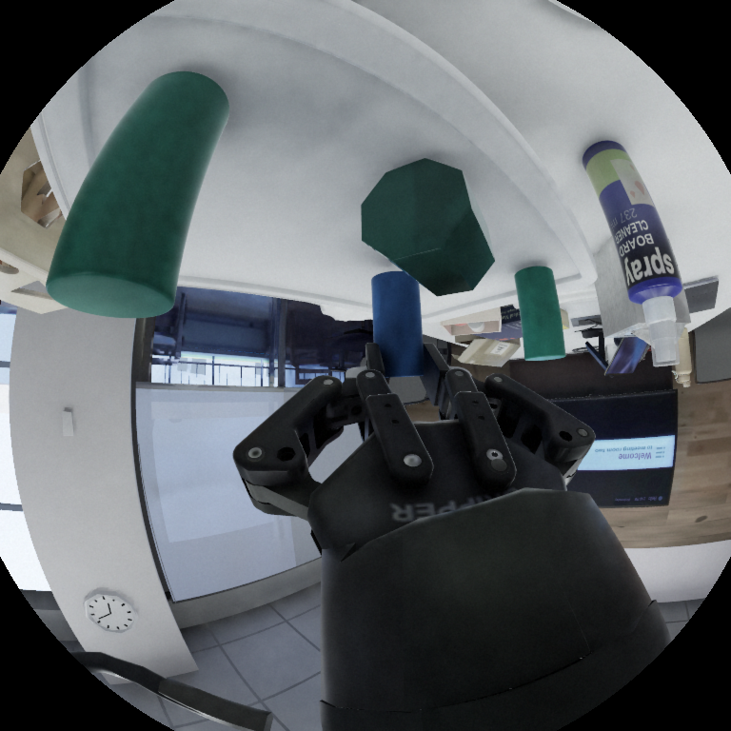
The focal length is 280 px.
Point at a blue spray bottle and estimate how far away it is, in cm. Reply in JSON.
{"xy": [661, 273], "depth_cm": 11.0}
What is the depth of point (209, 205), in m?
0.099
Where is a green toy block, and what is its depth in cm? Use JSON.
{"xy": [418, 199], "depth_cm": 7.8}
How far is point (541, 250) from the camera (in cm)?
14.2
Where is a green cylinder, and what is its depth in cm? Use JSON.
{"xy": [161, 188], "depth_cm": 3.5}
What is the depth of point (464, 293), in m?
0.230
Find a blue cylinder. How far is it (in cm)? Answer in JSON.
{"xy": [405, 323], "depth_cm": 15.5}
